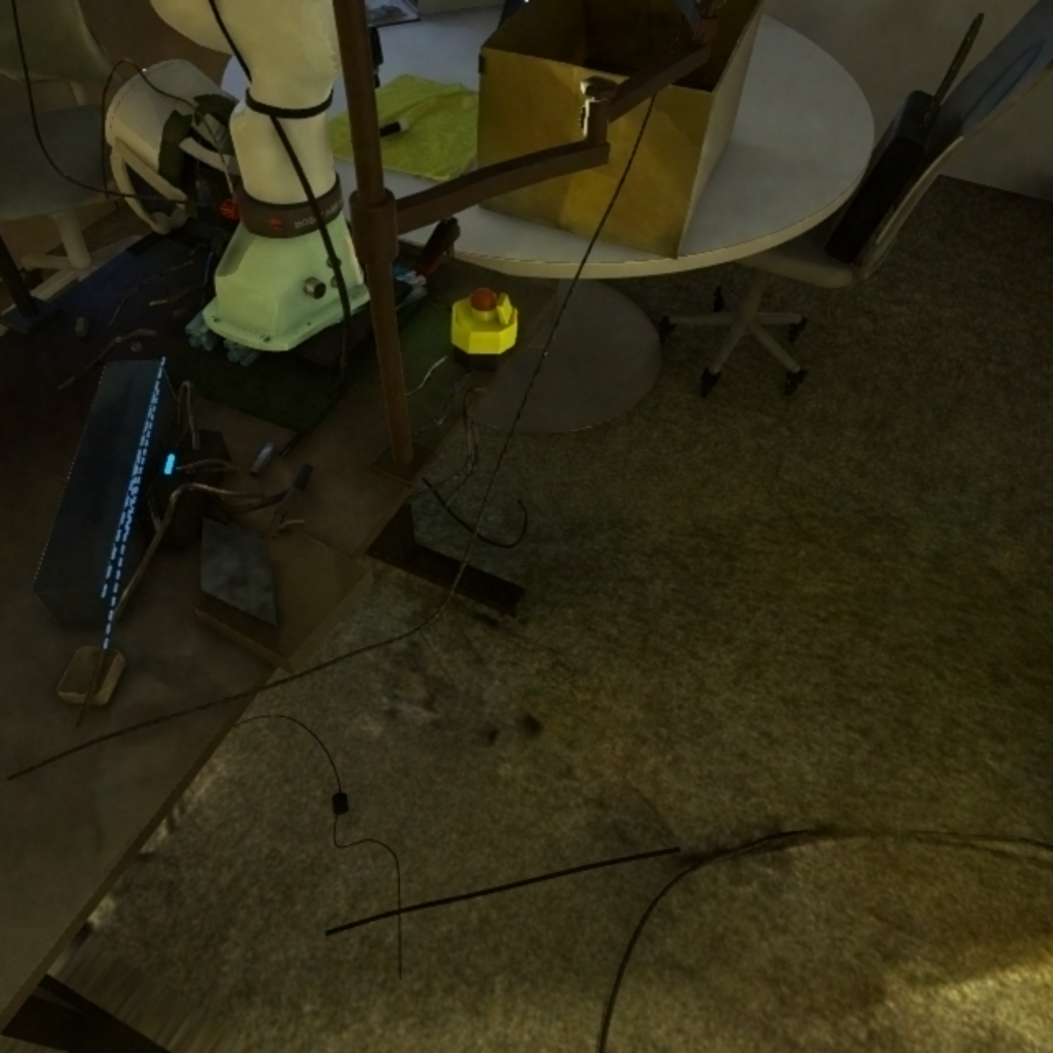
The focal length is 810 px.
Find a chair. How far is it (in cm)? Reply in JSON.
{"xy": [808, 262], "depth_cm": 179.5}
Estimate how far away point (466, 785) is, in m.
1.50
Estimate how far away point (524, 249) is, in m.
1.33
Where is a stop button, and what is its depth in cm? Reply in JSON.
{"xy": [489, 338], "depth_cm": 101.4}
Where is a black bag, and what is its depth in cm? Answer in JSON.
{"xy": [851, 239], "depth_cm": 175.0}
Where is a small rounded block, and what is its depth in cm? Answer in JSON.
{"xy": [79, 670], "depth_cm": 74.1}
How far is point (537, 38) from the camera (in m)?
1.33
